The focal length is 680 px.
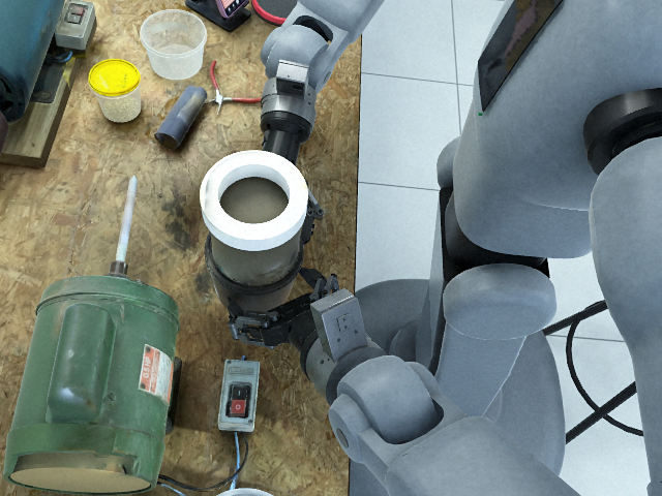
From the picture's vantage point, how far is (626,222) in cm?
45.8

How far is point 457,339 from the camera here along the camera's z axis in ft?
3.296

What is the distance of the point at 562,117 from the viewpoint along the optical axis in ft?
1.879

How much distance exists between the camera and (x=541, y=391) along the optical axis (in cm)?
150.6

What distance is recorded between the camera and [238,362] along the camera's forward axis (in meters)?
0.874

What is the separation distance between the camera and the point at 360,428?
0.575 m

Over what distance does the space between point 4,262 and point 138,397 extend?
36.1cm

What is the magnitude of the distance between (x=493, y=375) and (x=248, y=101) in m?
0.616

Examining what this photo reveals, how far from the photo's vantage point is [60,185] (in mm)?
1031

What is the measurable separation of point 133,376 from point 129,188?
29.6cm

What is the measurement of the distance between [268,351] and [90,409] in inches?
11.91

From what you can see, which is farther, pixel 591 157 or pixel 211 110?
pixel 211 110

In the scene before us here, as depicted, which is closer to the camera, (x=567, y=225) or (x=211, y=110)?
(x=567, y=225)

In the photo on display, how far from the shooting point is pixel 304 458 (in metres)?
0.874

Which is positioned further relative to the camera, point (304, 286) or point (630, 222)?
point (304, 286)

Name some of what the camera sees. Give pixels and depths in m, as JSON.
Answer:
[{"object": "empty clear plastic tub", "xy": [178, 38], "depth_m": 1.190}, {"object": "white ring", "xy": [231, 169], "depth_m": 0.734}, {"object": "green electric motor", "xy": [97, 342], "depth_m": 0.699}]

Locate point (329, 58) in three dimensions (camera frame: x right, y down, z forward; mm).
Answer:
(-2, -263, 942)

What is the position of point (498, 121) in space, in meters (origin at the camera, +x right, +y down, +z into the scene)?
(0.161, -0.122, 0.653)
